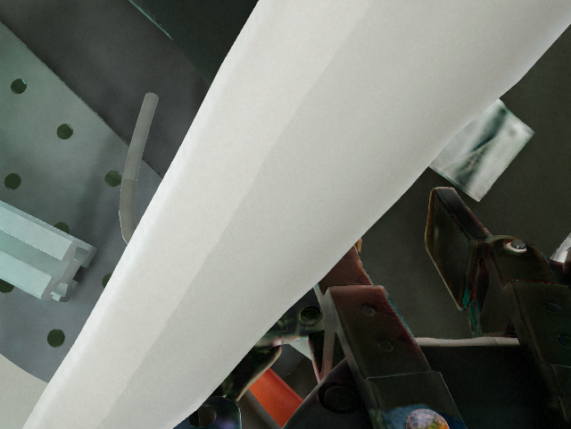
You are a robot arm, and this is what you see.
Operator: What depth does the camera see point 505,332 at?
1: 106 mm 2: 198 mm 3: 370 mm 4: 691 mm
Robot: 1
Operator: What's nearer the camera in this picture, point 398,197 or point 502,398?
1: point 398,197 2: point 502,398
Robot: 1
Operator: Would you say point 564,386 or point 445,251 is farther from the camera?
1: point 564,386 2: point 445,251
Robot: 2
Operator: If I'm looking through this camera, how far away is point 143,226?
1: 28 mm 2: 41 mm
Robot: 1
